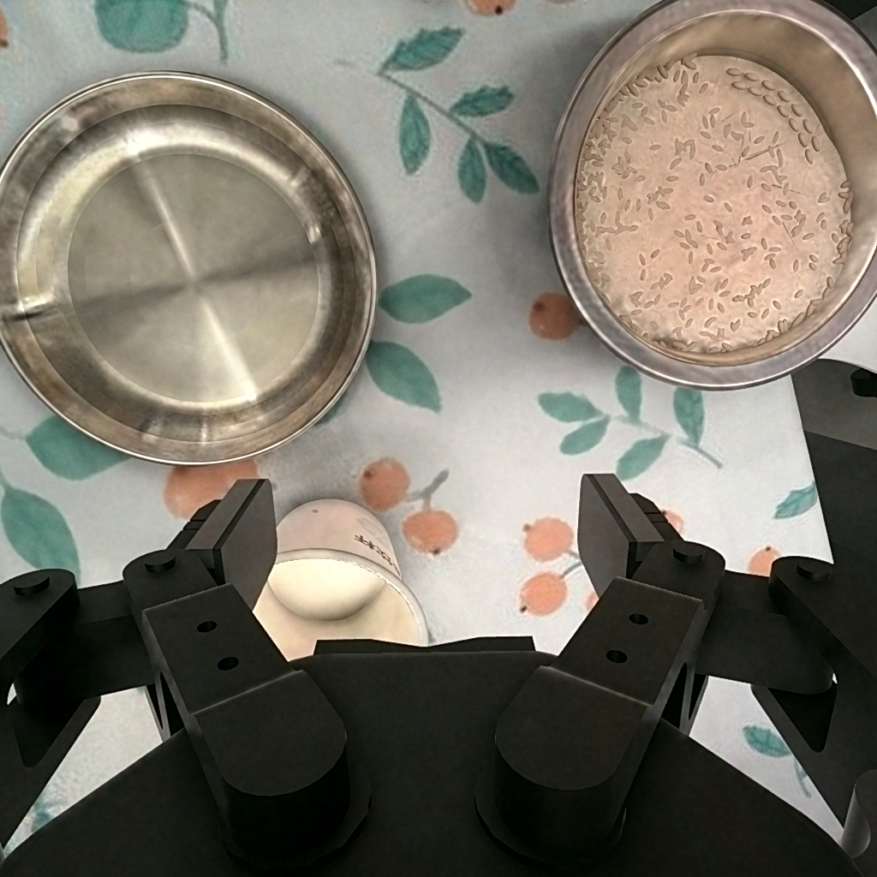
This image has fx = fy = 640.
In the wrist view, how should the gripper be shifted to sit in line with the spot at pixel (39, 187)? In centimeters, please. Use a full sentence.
The alignment correction needed for the spot at pixel (39, 187) in the gripper's own frame is 13.8 cm left and 7.8 cm up.
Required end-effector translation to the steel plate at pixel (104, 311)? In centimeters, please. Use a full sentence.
I can touch the steel plate with my fingertips by moving 12.2 cm left, 3.5 cm up and 10.3 cm forward.
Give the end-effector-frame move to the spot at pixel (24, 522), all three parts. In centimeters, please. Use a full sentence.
Reaching the spot at pixel (24, 522) means the fingers travel 16.1 cm left, 4.7 cm down and 9.0 cm forward.
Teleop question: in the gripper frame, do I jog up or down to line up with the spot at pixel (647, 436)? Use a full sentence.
In the tool frame, pointing straight at the spot at pixel (647, 436) requires the gripper to move down.
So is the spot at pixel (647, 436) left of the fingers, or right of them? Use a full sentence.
In this image, the spot at pixel (647, 436) sits on the gripper's right.
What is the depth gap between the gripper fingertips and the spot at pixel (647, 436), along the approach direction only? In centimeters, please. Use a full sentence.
Along the tool axis, the spot at pixel (647, 436) sits beyond the tool tip by 12.1 cm.
